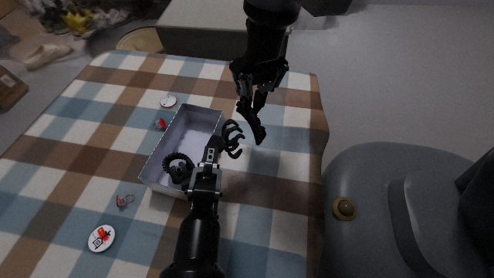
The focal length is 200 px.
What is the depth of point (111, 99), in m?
0.539
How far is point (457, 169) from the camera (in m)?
0.584
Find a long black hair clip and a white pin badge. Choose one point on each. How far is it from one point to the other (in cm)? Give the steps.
Long black hair clip: at (256, 123), depth ≈ 36.1 cm
White pin badge: at (99, 238), depth ≈ 35.3 cm
Difference in the image plane ≈ 34.6 cm
Depth difference = 36.1 - 35.3 = 0.8 cm
Distance = √(difference in the image plane² + depth difference²) = √(34.6² + 0.8²) = 34.6 cm
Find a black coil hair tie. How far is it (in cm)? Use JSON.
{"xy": [183, 155], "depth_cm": 40.7}
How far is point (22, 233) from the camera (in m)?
0.366
